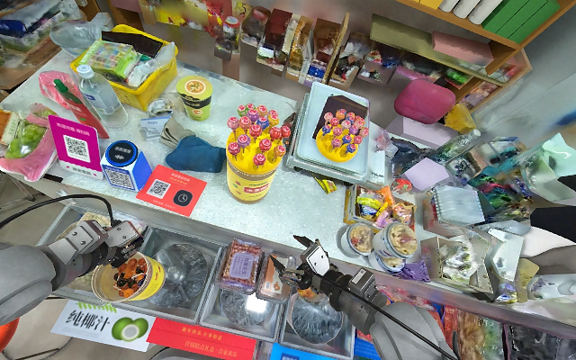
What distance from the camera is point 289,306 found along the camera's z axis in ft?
2.959

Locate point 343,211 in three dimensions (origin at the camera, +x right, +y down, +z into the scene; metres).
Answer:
(0.188, 0.106, 0.791)

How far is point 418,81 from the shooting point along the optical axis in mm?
1397

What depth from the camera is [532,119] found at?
1286 mm

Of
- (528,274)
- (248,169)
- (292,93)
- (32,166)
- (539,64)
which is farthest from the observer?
(292,93)

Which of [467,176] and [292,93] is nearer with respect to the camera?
[467,176]

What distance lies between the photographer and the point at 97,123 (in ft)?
2.144

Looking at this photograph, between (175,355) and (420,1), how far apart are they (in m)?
1.974

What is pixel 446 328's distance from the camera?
0.981m

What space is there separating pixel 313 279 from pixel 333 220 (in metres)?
0.329

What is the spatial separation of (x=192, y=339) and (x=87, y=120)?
80.5 cm

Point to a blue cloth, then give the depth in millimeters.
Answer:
(195, 161), 729 millimeters

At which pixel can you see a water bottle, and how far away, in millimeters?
(101, 91), 618 millimeters

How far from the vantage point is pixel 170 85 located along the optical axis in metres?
0.855

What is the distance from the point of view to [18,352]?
1103mm

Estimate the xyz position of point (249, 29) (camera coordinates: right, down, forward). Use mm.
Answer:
(-229, -901, 1390)

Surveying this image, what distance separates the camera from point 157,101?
78.5 centimetres

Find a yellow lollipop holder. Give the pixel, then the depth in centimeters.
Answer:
[341,145], 68.9 centimeters

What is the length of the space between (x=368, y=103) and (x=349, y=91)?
1062 mm

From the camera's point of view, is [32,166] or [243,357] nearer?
[32,166]
